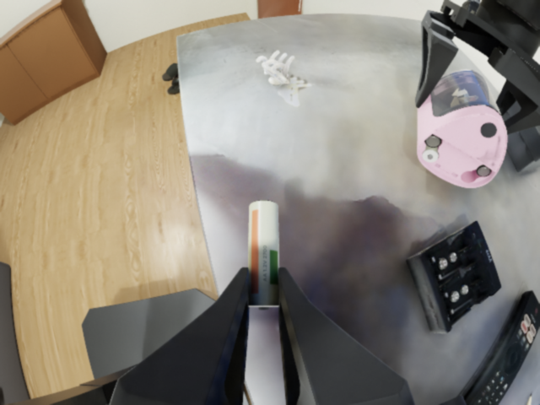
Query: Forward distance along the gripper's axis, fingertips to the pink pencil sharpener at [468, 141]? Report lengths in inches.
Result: Roughly 2.3in
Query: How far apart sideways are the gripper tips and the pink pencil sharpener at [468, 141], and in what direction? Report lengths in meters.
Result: Right by 0.148m
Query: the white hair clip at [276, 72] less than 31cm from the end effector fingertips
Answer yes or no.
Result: Yes
